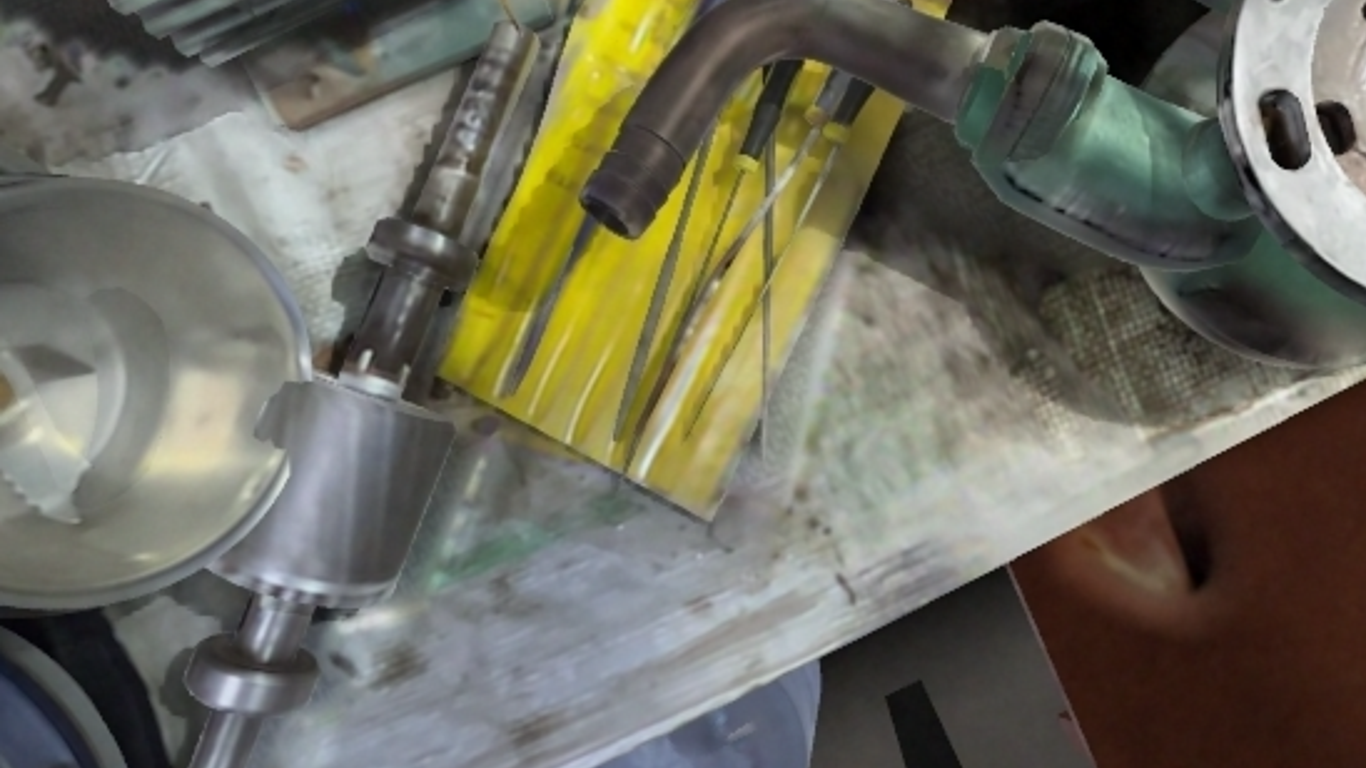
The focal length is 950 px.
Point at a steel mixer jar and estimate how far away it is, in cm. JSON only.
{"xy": [46, 412], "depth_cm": 26.9}
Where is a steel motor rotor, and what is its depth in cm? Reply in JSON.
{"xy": [350, 524], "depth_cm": 26.7}
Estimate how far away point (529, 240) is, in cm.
30.2
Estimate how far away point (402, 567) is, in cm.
29.3
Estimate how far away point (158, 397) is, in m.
0.27
